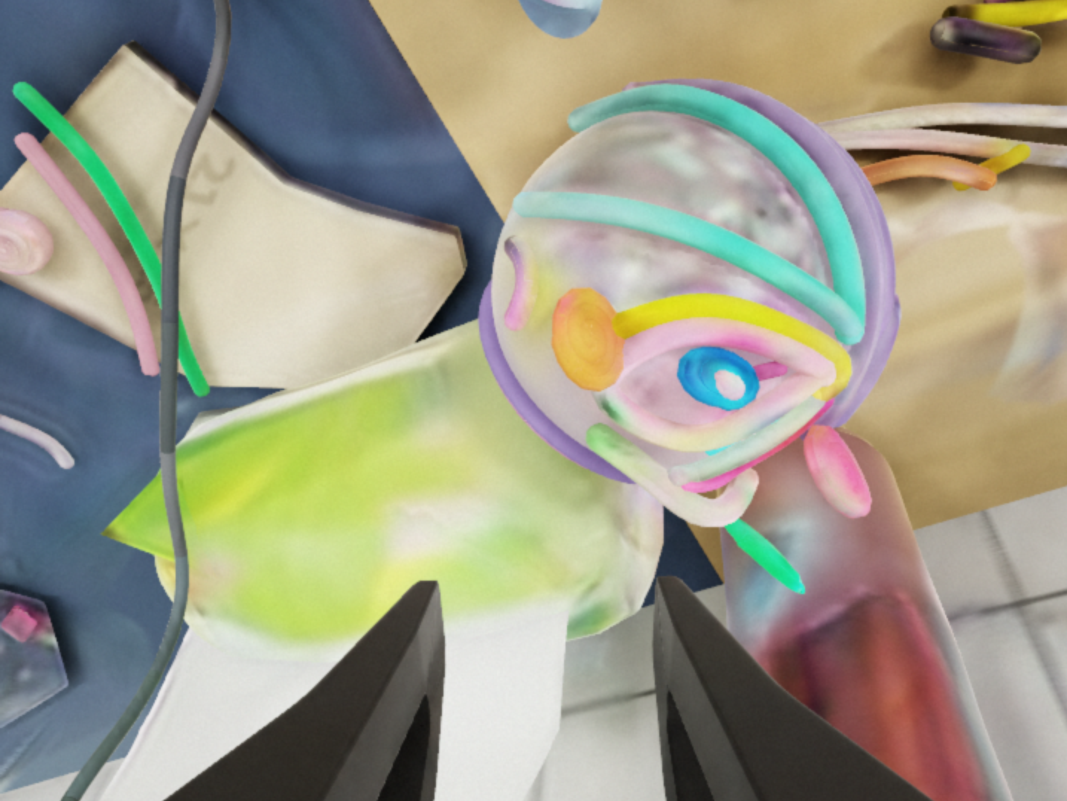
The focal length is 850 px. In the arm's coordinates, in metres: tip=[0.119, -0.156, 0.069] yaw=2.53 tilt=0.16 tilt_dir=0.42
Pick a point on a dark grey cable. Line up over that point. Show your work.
Dark grey cable: at (168, 381)
Where the gripper would land: (582, 304)
Error right in the picture: about -0.107 m
Error up in the picture: about -0.032 m
Picture right, in the arm's axes = (cos(yaw), sin(yaw)) = (cos(2.53), sin(2.53)) = (-0.819, 0.574)
Picture up, in the arm's axes = (-sin(yaw), cos(yaw)) = (-0.574, -0.819)
Move = error right * picture right + error up * picture up = -0.107 * (-0.819, 0.574) + (-0.032) * (-0.574, -0.819) = (0.106, -0.035) m
New position = tip + move = (0.119, -0.156) + (0.106, -0.035) = (0.225, -0.191) m
Distance to move = sqrt(0.106^2 + (-0.035)^2) = 0.112 m
Lined up before moving (within 0.02 m)? 0.112 >= 0.02, so no
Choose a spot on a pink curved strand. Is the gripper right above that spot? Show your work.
Pink curved strand: at (148, 343)
Where the gripper would land: (582, 304)
Error right in the picture: about -0.165 m
Error up in the picture: about -0.075 m
Picture right, in the arm's axes = (cos(yaw), sin(yaw)) = (cos(2.53), sin(2.53)) = (-0.819, 0.574)
Picture up, in the arm's axes = (-sin(yaw), cos(yaw)) = (-0.574, -0.819)
Move = error right * picture right + error up * picture up = -0.165 * (-0.819, 0.574) + (-0.075) * (-0.574, -0.819) = (0.178, -0.033) m
New position = tip + move = (0.119, -0.156) + (0.178, -0.033) = (0.297, -0.189) m
Distance to move = sqrt(0.178^2 + (-0.033)^2) = 0.181 m
Lined up (within 0.02 m)? 0.181 >= 0.02, so no
